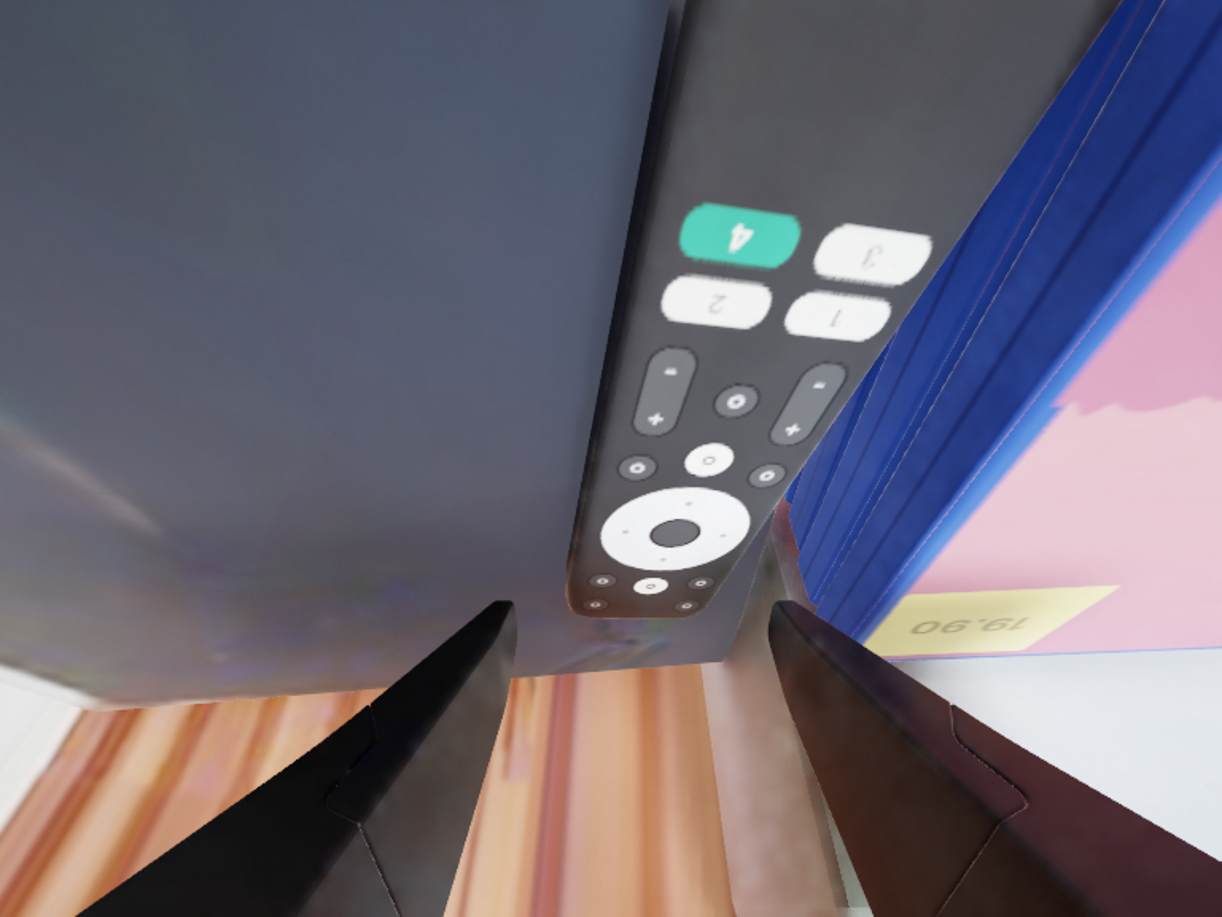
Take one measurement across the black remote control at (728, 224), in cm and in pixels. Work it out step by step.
Actual span ≈ 3.9 cm
Endpoints: (639, 163), (892, 337)
Apparent span = √((892 - 639)² + (337 - 163)²) = 307 px
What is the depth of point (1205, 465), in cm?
6.3
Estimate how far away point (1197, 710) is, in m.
0.119
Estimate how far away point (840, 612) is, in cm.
11.0
